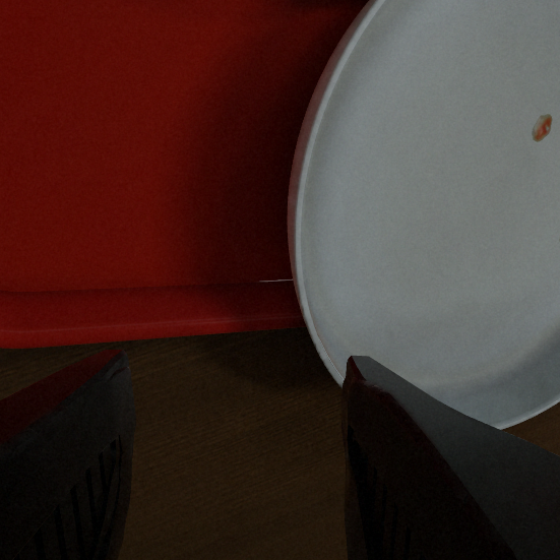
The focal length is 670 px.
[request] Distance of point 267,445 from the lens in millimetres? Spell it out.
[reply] Two hundred eighty-three millimetres
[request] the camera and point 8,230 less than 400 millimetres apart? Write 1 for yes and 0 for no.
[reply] 1
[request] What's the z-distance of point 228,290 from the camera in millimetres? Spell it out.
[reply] Two hundred twenty-three millimetres
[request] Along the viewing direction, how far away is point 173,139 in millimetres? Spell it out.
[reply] One hundred ninety-three millimetres
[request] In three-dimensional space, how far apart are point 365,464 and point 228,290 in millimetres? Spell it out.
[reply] One hundred thirty-eight millimetres
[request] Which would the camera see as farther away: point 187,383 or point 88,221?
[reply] Point 187,383
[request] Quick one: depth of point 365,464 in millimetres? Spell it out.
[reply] Ninety millimetres
